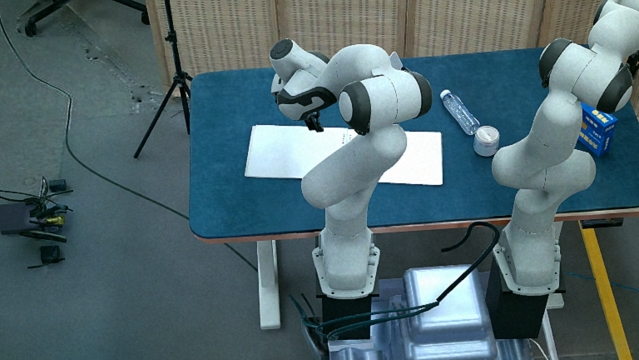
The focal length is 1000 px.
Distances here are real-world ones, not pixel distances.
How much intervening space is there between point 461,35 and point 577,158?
1.420 m

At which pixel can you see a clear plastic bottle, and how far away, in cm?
(453, 107), 310.0 cm

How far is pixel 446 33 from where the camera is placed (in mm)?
3814

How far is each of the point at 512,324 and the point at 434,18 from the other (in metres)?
1.355

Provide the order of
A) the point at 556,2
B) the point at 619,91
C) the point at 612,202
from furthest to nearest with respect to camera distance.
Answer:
the point at 556,2 → the point at 612,202 → the point at 619,91

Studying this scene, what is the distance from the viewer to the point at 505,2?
361.7 centimetres

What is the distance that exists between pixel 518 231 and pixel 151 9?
1.919 m

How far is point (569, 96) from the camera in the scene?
7.397 ft

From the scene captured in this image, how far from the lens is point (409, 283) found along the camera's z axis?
2.674 metres

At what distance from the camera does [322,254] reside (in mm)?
2721

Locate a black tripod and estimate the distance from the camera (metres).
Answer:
[176,79], 3.844 metres

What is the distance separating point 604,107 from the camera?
7.296 feet

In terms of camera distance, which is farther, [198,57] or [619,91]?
[198,57]

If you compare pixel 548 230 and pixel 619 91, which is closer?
pixel 619 91

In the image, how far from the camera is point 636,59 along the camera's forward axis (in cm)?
267.0

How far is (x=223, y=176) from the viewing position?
2.981 meters

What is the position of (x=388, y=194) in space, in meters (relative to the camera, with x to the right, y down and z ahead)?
(0.204, 0.043, 2.921)

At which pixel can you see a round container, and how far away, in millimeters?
(488, 149), 2988 millimeters

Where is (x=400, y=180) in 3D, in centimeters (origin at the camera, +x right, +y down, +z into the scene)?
(24.1, 0.1, 295.2)

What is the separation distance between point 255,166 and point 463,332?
821 millimetres
